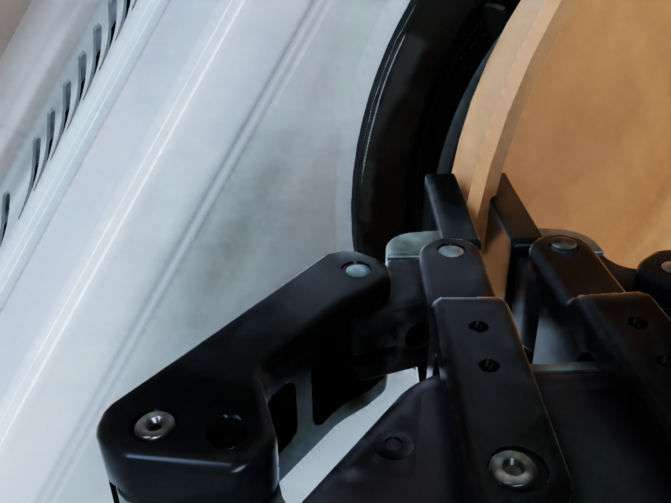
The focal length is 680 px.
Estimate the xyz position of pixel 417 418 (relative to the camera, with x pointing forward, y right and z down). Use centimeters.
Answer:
(9.1, 1.1, 2.2)

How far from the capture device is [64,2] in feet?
0.87

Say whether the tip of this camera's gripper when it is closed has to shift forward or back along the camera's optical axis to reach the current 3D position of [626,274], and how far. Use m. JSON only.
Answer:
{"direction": "back", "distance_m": 0.043}

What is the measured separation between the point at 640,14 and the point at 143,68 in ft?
0.49

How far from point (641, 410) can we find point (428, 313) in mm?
38

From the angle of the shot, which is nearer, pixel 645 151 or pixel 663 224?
pixel 645 151

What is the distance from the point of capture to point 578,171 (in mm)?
222

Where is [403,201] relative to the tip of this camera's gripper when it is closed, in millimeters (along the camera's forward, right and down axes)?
(36, -11, -5)

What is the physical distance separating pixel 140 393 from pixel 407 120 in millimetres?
129

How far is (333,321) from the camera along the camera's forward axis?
113 millimetres

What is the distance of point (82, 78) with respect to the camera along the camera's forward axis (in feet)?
0.78

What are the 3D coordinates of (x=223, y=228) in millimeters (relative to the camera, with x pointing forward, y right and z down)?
(185, -31, -6)

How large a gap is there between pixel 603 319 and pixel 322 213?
113 millimetres

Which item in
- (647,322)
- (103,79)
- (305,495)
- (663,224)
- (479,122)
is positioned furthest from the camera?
(663,224)

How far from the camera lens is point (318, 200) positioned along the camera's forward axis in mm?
199

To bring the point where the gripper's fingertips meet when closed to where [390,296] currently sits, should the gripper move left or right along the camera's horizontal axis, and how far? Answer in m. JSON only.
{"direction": "left", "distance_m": 0.022}

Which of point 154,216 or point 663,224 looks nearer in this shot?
point 154,216

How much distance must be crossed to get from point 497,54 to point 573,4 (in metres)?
0.02

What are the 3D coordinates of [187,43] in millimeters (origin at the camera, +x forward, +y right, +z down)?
(165, -36, -51)

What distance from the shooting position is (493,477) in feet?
0.24

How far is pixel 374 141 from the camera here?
7.76 inches

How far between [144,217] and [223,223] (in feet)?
0.08

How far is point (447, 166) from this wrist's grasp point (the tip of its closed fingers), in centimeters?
3.1

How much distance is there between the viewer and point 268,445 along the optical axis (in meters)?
0.09

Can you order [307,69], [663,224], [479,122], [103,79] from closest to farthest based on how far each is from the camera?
[479,122]
[307,69]
[103,79]
[663,224]

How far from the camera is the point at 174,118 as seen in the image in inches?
6.33

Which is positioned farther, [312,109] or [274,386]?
[312,109]
